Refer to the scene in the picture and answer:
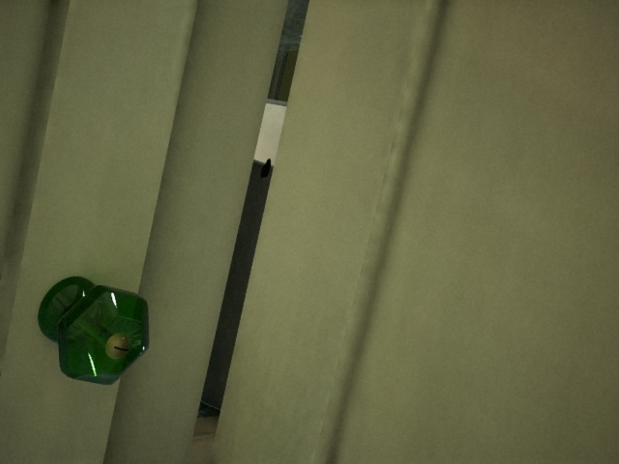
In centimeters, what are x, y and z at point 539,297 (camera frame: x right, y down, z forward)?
(6.6, 1.9, 53.4)

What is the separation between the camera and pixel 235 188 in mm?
597

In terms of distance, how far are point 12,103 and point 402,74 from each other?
11.6 cm

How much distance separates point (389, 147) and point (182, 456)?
141mm

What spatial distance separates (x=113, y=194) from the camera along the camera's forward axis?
1.837 feet

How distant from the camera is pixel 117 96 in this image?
0.547 meters

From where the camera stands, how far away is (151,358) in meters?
0.602

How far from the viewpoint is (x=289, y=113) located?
586 millimetres

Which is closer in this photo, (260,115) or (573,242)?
(573,242)

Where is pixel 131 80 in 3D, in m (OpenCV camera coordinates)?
(-0.053, -0.045, 0.548)

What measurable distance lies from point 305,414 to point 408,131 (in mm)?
100

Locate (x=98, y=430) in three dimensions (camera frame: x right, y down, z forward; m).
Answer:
(-0.068, 0.064, 0.592)

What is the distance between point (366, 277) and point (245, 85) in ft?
0.235

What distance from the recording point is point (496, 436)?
1.802ft

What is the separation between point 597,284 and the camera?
20.44 inches

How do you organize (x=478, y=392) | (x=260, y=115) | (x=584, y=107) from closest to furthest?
1. (x=584, y=107)
2. (x=478, y=392)
3. (x=260, y=115)

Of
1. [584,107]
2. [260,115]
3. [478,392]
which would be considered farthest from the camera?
[260,115]

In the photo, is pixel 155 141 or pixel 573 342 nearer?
pixel 573 342

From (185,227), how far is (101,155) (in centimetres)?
4.9

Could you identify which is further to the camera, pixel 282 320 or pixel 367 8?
pixel 282 320

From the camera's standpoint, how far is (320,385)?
23.14 inches

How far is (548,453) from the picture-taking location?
21.12 inches

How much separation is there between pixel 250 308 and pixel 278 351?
0.018m
